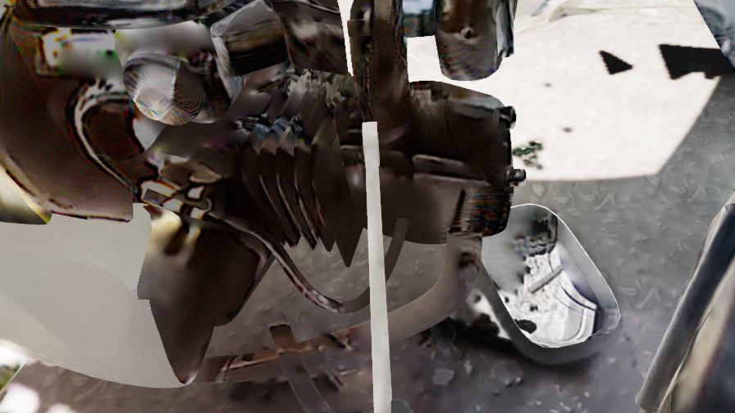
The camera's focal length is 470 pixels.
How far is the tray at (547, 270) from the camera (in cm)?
65.9
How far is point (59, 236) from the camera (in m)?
0.27
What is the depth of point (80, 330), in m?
0.28
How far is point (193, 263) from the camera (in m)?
0.29
